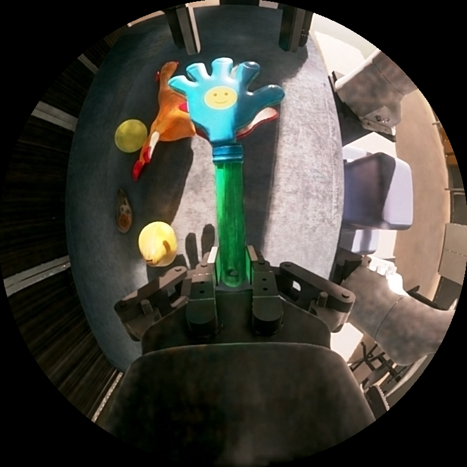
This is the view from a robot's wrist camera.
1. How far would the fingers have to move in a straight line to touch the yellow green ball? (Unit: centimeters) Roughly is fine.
27 cm
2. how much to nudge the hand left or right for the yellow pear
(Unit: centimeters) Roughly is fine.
12 cm left
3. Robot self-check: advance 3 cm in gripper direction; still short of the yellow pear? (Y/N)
Y
